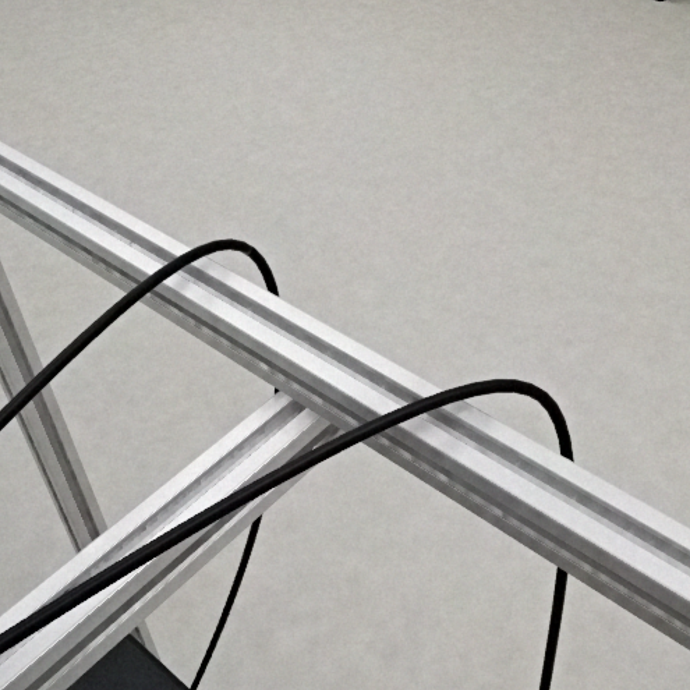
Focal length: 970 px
> Compared to point 685,548, how much farther from the lens is point 53,335? I need it in metres.
1.22
> Is the camera closer to point 25,496 than to point 544,208?
Yes
> What's the z-distance of point 367,293 from the camera? I need it in metres.
1.47
> What is the direct line distance between point 53,335 and point 367,293? I need it in metres.
0.46
> Distance of point 108,338 from the lens? I need it in metres.
1.46
> For this image, determine the depth of point 391,354. I need it in metres.
1.37
